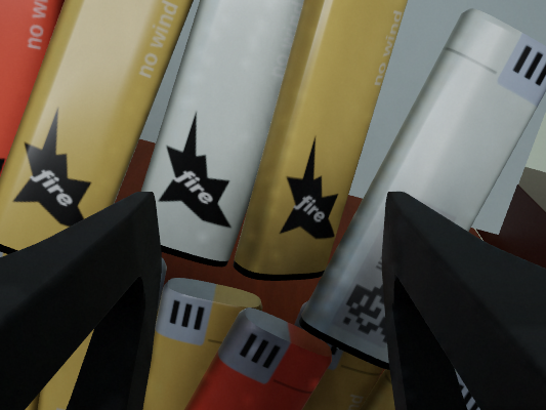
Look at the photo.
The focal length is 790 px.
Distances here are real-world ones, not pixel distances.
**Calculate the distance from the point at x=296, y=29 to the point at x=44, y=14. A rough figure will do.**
5 cm

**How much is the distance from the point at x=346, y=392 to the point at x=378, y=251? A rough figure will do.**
4 cm

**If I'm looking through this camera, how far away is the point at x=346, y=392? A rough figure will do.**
20 cm

